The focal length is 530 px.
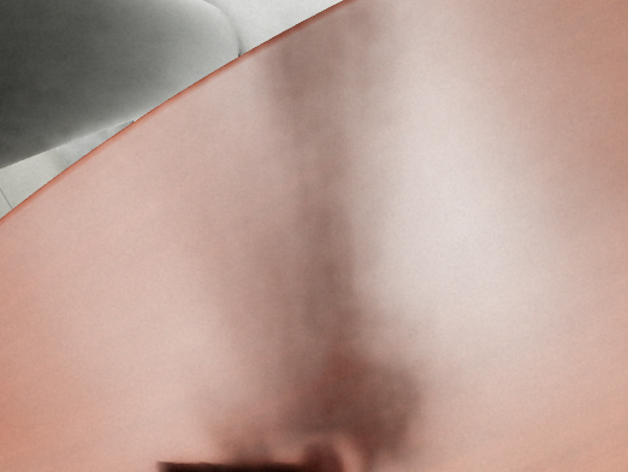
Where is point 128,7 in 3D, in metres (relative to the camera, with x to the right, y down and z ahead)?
(-0.107, -0.135, 0.277)

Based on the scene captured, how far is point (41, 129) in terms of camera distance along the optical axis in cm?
22.0

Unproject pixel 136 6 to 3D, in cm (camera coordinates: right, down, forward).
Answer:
(-10.7, -14.2, 29.1)

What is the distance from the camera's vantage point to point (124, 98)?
0.31 meters

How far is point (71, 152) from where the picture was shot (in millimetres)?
667

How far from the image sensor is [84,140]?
2.170 feet

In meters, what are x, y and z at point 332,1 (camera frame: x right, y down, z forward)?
(0.024, -0.283, 0.596)

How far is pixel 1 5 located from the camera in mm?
155

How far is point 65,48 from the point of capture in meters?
0.21

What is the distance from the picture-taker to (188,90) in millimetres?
164

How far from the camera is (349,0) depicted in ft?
0.50

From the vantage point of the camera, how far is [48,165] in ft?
3.06
